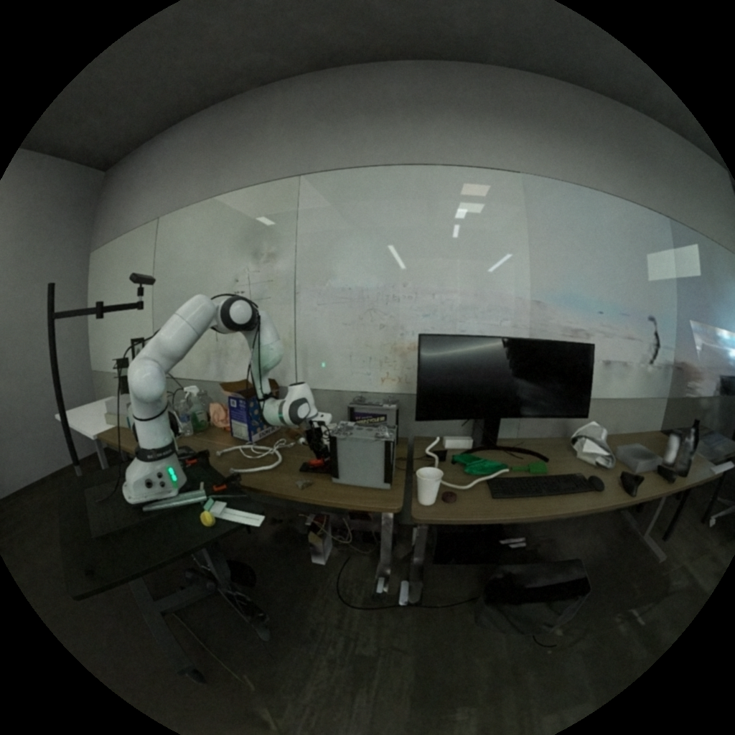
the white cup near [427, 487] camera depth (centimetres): 84.9
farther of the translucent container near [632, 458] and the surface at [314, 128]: surface at [314, 128]
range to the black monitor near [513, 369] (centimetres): 111.2
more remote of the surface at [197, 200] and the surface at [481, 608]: surface at [197, 200]
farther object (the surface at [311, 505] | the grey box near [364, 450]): surface at [311, 505]
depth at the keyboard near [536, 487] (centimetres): 87.3
